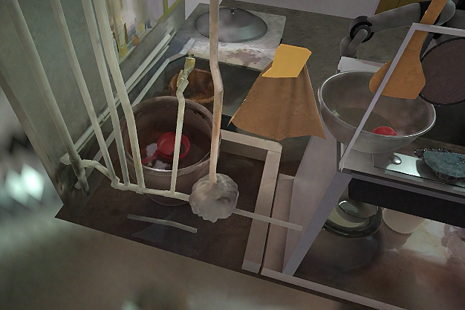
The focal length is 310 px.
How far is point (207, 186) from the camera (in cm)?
117.0
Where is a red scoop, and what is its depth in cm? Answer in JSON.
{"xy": [165, 146], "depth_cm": 158.5}
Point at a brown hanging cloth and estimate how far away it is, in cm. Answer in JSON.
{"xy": [281, 104], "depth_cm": 81.1}
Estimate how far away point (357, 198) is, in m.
1.05
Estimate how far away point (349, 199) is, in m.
1.50
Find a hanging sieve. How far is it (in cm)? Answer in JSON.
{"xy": [451, 66], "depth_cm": 66.3}
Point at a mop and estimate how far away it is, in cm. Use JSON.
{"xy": [212, 189], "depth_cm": 115.1}
